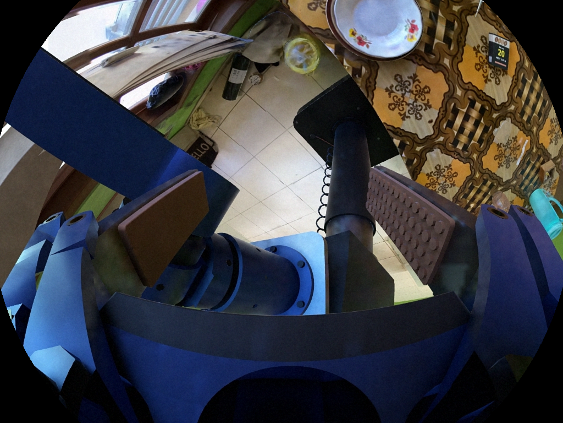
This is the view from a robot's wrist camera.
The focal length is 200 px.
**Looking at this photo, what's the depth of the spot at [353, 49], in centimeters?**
32.4cm.

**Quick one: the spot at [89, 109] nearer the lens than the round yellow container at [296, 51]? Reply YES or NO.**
YES.

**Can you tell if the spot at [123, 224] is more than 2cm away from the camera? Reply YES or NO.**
YES.

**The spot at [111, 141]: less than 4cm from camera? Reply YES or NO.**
NO.

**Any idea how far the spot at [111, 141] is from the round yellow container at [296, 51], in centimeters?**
101.4cm.

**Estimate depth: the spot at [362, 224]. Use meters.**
0.504m.

